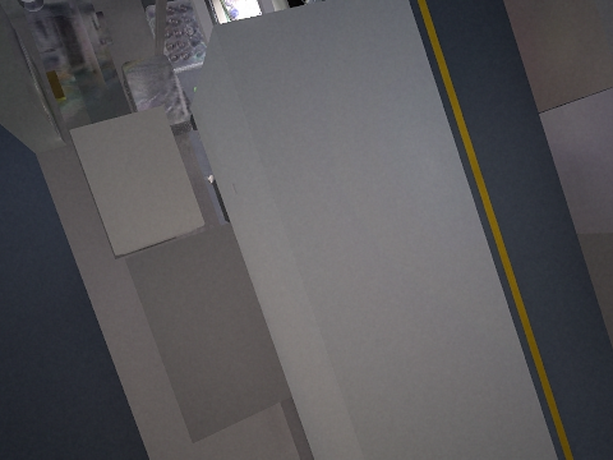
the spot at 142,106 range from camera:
2.12 meters
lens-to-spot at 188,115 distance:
2.18 meters
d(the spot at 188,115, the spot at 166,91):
0.15 meters
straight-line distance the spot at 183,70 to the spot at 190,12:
0.29 meters
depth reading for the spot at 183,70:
2.41 meters
